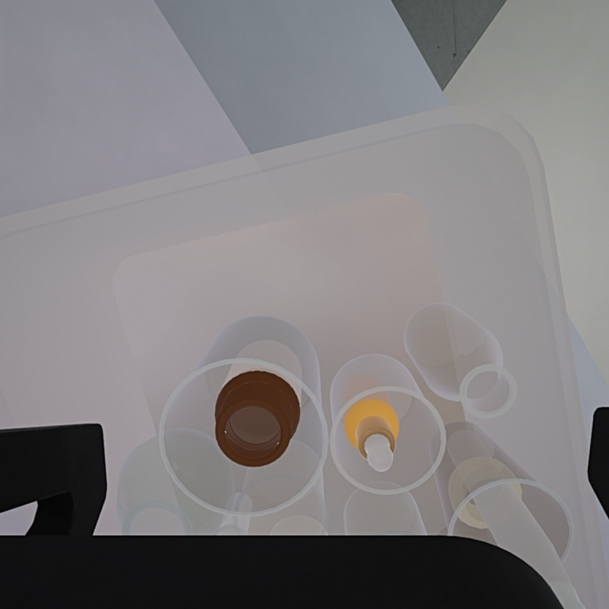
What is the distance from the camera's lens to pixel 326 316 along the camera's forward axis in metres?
0.326

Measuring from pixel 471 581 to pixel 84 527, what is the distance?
0.088 metres

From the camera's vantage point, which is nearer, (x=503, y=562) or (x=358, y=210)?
(x=503, y=562)

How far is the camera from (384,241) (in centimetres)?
31.7

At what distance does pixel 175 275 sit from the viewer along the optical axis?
1.056 feet

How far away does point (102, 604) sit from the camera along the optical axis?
0.84 inches

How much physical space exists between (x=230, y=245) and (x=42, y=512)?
239 mm

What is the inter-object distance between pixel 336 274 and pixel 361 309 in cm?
2.5

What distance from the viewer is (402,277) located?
1.053 ft

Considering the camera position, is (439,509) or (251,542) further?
(439,509)

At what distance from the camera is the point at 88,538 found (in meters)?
0.024

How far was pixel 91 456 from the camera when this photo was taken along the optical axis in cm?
9.6

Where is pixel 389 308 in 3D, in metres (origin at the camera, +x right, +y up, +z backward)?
(0.049, -0.002, -0.324)

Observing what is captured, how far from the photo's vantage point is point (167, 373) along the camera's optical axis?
33.3cm

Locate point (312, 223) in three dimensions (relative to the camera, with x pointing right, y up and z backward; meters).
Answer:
(0.005, 0.046, -0.315)

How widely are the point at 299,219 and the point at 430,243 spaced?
0.076 m

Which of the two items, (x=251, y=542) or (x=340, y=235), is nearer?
(x=251, y=542)

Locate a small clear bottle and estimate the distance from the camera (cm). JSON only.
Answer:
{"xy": [481, 386], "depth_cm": 28.4}
